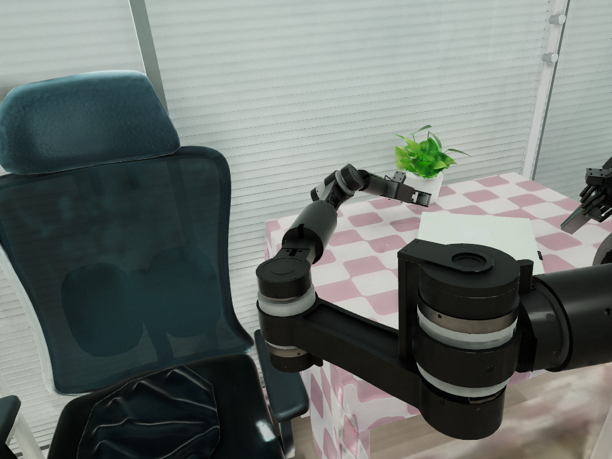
point (587, 173) distance from the green plant near (432, 176) - 0.409 meters
lens-to-green plant near (432, 176) distance - 1.134 meters
straight-line distance point (465, 231) to point (343, 171) - 0.314 meters
point (465, 231) depth from viewpoint - 0.948 meters
